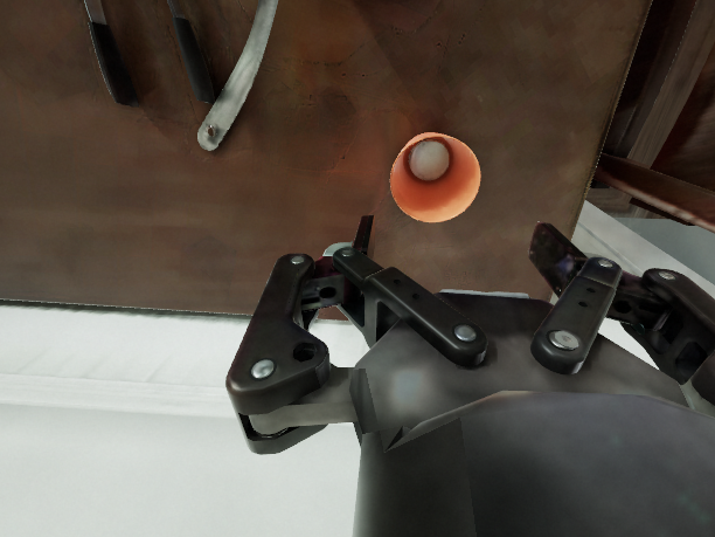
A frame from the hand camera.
Question: What lateral correction lines the TCP up with the orange cup @ (407, 186)? Use centimetres. A rough figure will do. Write numbers in words.
Answer: left: two centimetres

Question: How far past the fingertips, in the pointing direction, is the utensils @ (102, 40)? Use centimetres. A rough figure will do. Write numbers in words.
Answer: sixteen centimetres

Question: Report the horizontal and vertical correction that brings the gripper in line with the utensils @ (102, 40). Use centimetres. A rough figure will do. Write numbers in words.
Answer: left: thirty-one centimetres, then up: eleven centimetres

Question: Could you tell me how far to the left or right the surface at (277, 217) is from the fingers? Use centimetres. A rough figure will do. Write numbers in words.
Answer: left: eighteen centimetres

Question: Say whether the surface at (331, 73) is less than 10 centimetres from the pincer tips. Write 1 for yes and 0 for no.
Answer: 0

